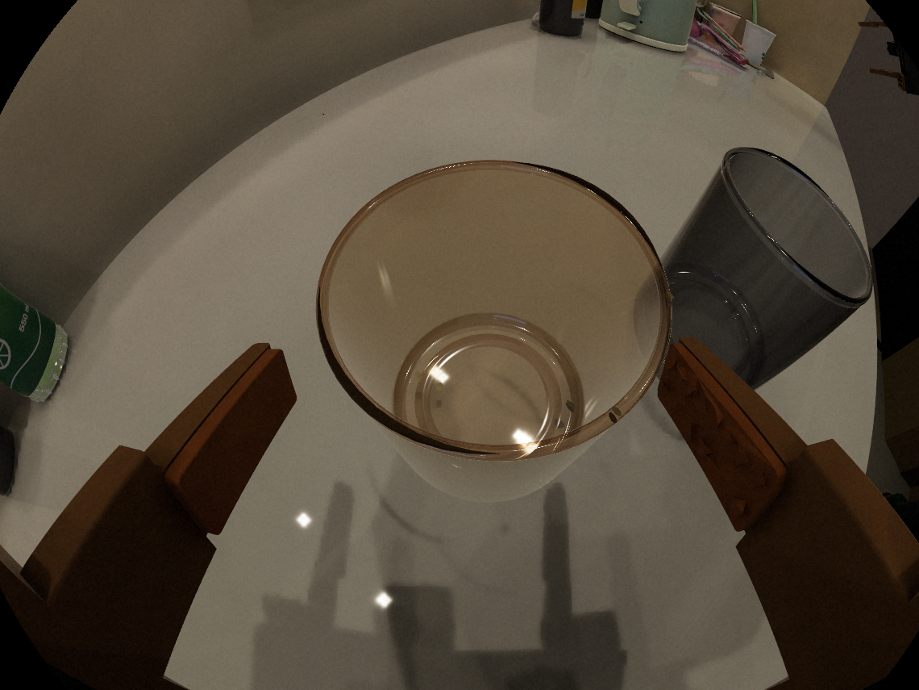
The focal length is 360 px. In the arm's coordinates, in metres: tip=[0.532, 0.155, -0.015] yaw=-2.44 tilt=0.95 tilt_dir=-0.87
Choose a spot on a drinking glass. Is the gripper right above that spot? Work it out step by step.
Drinking glass: pixel (467, 290)
Spot straight below the gripper: (477, 447)
Offset right in the picture ≈ -0.002 m
Offset up in the picture ≈ 0.053 m
Picture right, in the arm's axes = (cos(yaw), sin(yaw)) = (cos(-2.44), sin(-2.44)) = (-0.764, -0.645)
Picture up, in the arm's axes = (-sin(yaw), cos(yaw)) = (0.645, -0.764)
Move = offset right * picture right + offset up * picture up = -0.002 * (-0.764, -0.645) + 0.053 * (0.645, -0.764) = (0.036, -0.039) m
Target = tip + move = (0.532, 0.155) + (0.036, -0.039) = (0.568, 0.116) m
Distance to move = sqrt(0.036^2 + (-0.039)^2) = 0.053 m
Lined up (within 0.02 m)? 0.053 >= 0.02, so no
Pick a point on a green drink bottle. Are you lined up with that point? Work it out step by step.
Green drink bottle: pixel (60, 339)
Spot straight below the gripper: (477, 447)
Offset right in the picture ≈ -0.339 m
Offset up in the picture ≈ 0.053 m
Picture right, in the arm's axes = (cos(yaw), sin(yaw)) = (cos(-2.44), sin(-2.44)) = (-0.764, -0.645)
Picture up, in the arm's axes = (-sin(yaw), cos(yaw)) = (0.645, -0.764)
Move = offset right * picture right + offset up * picture up = -0.339 * (-0.764, -0.645) + 0.053 * (0.645, -0.764) = (0.293, 0.178) m
Target = tip + move = (0.532, 0.155) + (0.293, 0.178) = (0.825, 0.333) m
Distance to move = sqrt(0.293^2 + 0.178^2) = 0.343 m
Lined up (within 0.02 m)? 0.343 >= 0.02, so no
